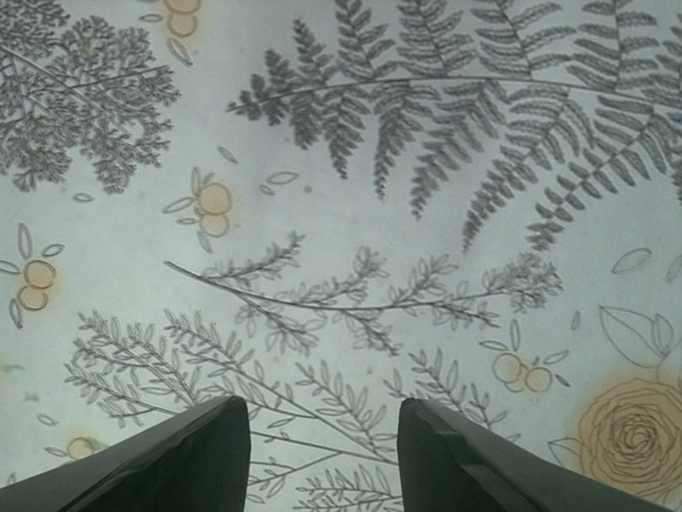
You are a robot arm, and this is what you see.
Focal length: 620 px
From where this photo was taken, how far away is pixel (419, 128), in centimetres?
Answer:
About 18.6 centimetres.
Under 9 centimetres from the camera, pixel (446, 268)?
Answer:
no
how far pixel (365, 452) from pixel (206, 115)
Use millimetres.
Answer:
Best guess: 118 millimetres.
